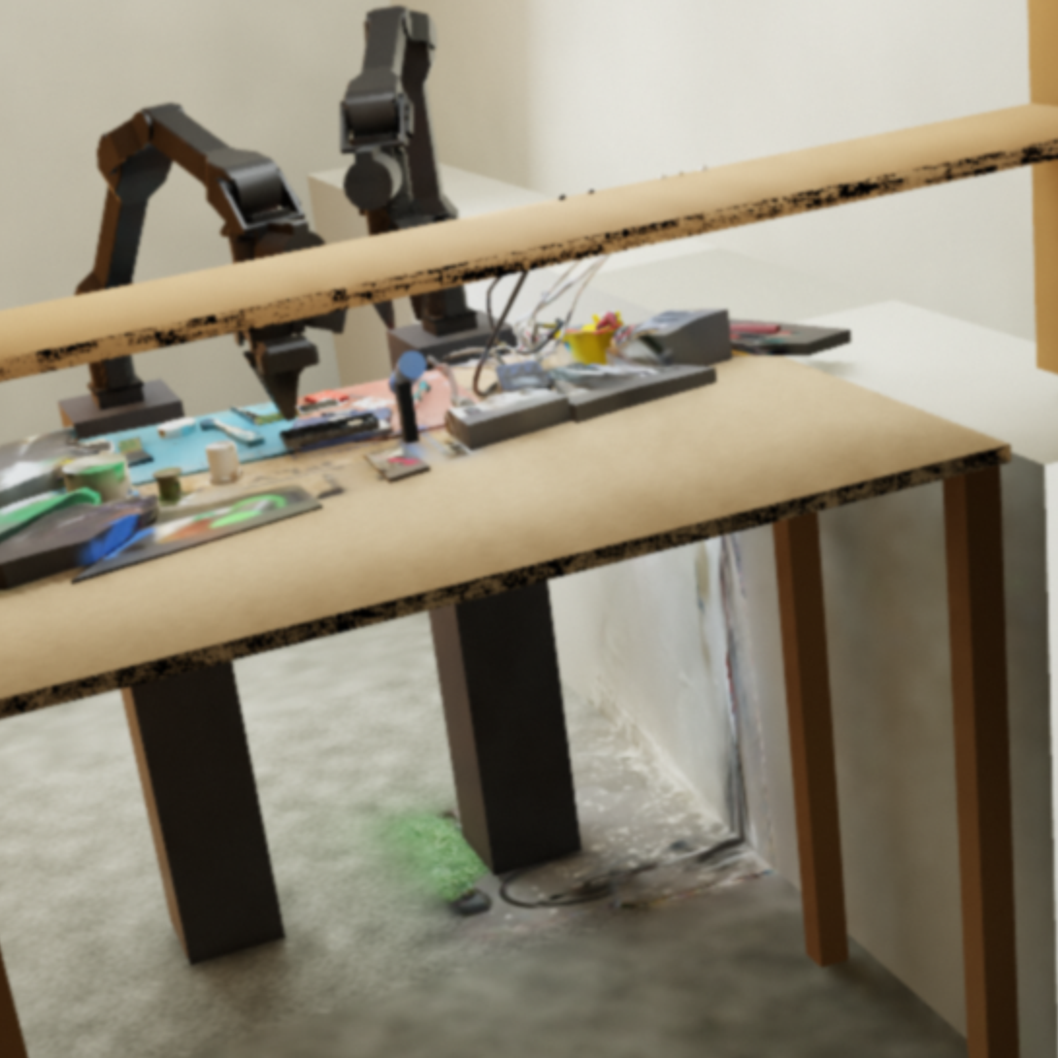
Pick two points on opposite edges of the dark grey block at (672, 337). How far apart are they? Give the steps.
Actual span ≈ 13.8 cm
Endpoints: (611, 337), (729, 337)
Span in pixels = 729 − 611 = 118 px
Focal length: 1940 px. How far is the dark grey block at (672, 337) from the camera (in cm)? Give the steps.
Depth = focal length × actual span / span in pixels = 1940 × 13.8 / 118 = 226.9 cm
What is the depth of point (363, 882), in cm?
288.7
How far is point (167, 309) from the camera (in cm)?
161.2
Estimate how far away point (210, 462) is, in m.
2.09
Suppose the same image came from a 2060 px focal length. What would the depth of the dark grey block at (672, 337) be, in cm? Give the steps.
Depth = focal length × actual span / span in pixels = 2060 × 13.8 / 118 = 240.9 cm
